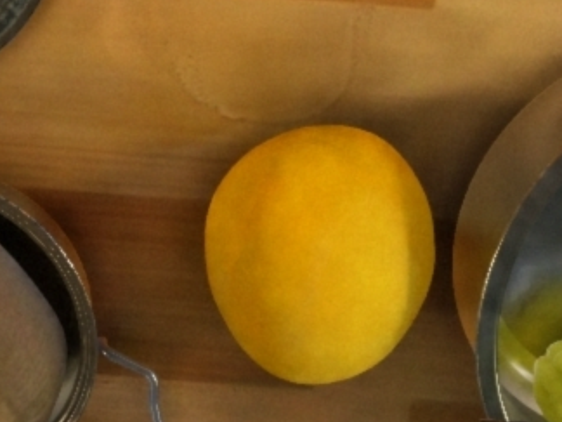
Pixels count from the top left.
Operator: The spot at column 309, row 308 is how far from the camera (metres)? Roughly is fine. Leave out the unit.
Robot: 0.21
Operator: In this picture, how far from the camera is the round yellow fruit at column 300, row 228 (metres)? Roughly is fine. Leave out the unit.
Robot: 0.21
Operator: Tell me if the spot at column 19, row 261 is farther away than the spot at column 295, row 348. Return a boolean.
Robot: True
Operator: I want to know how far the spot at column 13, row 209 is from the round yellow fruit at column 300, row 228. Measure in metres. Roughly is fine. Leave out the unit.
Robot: 0.08
